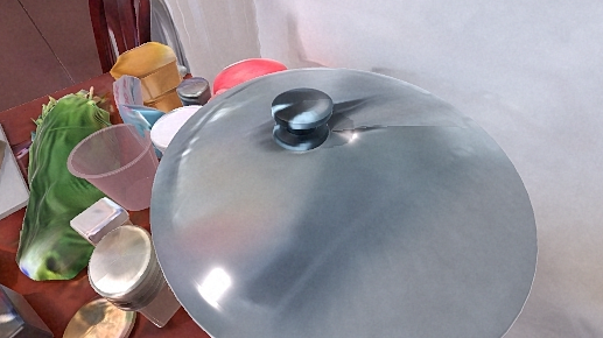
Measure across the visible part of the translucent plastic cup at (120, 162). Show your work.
Real size ≈ 8.7 cm
Endpoints: (102, 191), (139, 134)
Apparent size = sqrt((139 - 102)^2 + (191 - 134)^2) = 68 px
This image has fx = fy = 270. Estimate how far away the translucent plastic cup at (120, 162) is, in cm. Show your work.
Depth = focal length * real size / apparent size = 270 * 8.7 / 68 = 34.5 cm
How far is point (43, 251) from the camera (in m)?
0.316
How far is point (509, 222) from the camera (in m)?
0.175
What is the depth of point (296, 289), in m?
0.145
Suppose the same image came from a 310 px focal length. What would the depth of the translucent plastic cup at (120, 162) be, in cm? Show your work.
Depth = focal length * real size / apparent size = 310 * 8.7 / 68 = 39.7 cm
